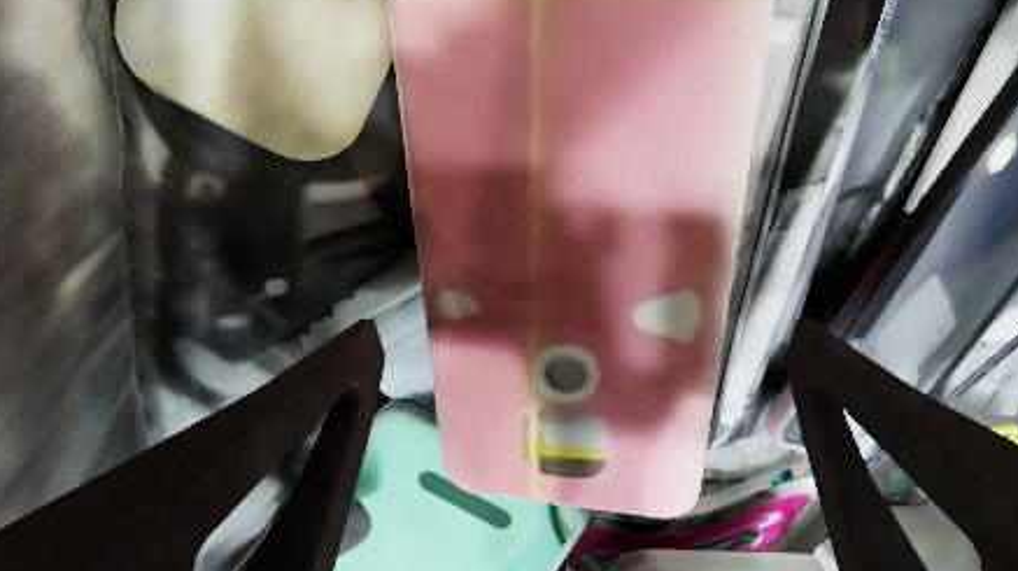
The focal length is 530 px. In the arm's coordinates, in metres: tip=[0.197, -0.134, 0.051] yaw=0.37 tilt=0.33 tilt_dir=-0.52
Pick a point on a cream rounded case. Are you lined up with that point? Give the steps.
Cream rounded case: at (304, 92)
Spot straight below the gripper: (578, 311)
Gap right in the image ~ -0.054 m
Gap up in the image ~ 0.043 m
Image right, in the arm's axes = (cos(yaw), sin(yaw)) = (cos(0.37), sin(0.37)) = (0.932, 0.362)
Image up, in the arm's axes = (-sin(yaw), cos(yaw)) = (-0.362, 0.932)
Move = gap right * image right + gap up * image up = -0.054 * (0.932, 0.362) + 0.043 * (-0.362, 0.932) = (-0.066, 0.021) m
New position = tip + move = (0.197, -0.134) + (-0.066, 0.021) = (0.131, -0.113) m
Distance to move = sqrt((-0.066)**2 + 0.021**2) = 0.069 m
Lined up (within 0.02 m)? 0.069 >= 0.02, so no
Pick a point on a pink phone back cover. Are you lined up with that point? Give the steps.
Pink phone back cover: at (574, 45)
Spot straight below the gripper: (578, 311)
Gap right in the image ~ 0.006 m
Gap up in the image ~ 0.056 m
Image right, in the arm's axes = (cos(yaw), sin(yaw)) = (cos(0.37), sin(0.37)) = (0.932, 0.362)
Image up, in the arm's axes = (-sin(yaw), cos(yaw)) = (-0.362, 0.932)
Move = gap right * image right + gap up * image up = 0.006 * (0.932, 0.362) + 0.056 * (-0.362, 0.932) = (-0.015, 0.054) m
New position = tip + move = (0.197, -0.134) + (-0.015, 0.054) = (0.182, -0.080) m
Distance to move = sqrt((-0.015)**2 + 0.054**2) = 0.056 m
Lined up (within 0.02 m)? 0.056 >= 0.02, so no
